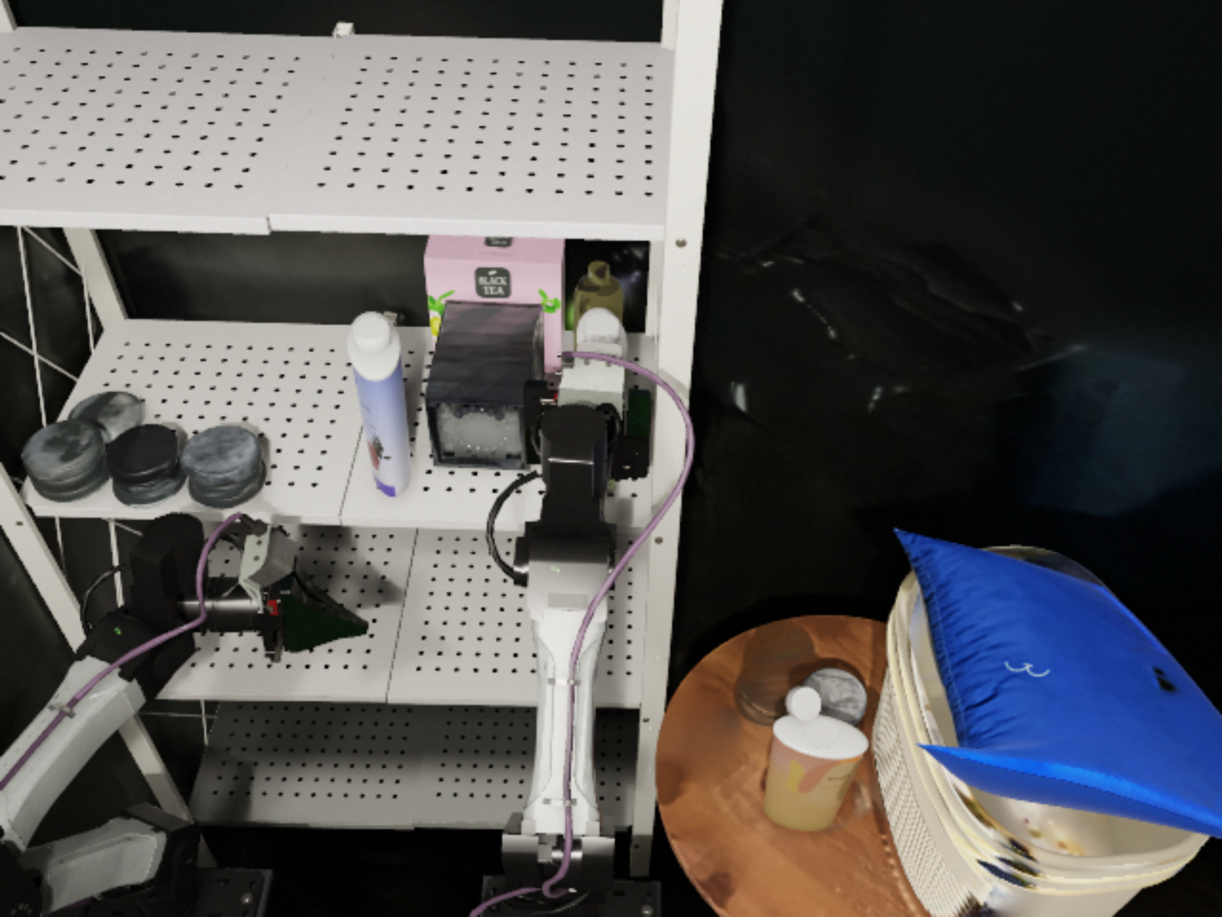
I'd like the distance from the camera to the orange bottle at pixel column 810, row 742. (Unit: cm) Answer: Close to 127.2 cm.
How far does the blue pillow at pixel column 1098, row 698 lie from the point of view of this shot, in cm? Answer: About 112.0 cm from the camera.
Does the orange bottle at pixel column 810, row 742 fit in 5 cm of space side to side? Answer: No
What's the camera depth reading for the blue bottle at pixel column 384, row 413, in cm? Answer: Estimated at 117.6 cm.
